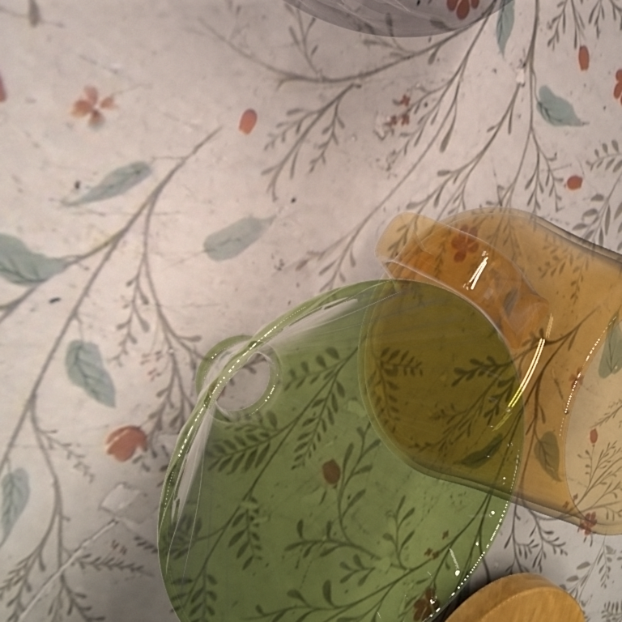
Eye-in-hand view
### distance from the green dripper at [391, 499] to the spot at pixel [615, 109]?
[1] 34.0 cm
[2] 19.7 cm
[2] 19.7 cm

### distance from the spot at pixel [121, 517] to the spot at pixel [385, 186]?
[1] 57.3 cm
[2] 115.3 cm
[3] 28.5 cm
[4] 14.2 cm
[4] 14.2 cm

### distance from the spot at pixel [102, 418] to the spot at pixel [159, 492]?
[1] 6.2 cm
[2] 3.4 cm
[2] 3.4 cm

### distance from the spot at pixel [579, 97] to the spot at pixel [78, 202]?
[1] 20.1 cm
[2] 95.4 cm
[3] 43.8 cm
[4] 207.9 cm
[1] 20.1 cm

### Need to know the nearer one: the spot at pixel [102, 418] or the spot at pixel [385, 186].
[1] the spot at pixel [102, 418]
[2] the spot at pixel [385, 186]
[1] the spot at pixel [102, 418]

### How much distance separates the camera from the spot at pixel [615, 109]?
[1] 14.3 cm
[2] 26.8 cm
[2] 26.8 cm

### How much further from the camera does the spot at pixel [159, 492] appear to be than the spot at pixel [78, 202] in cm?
3.2 cm

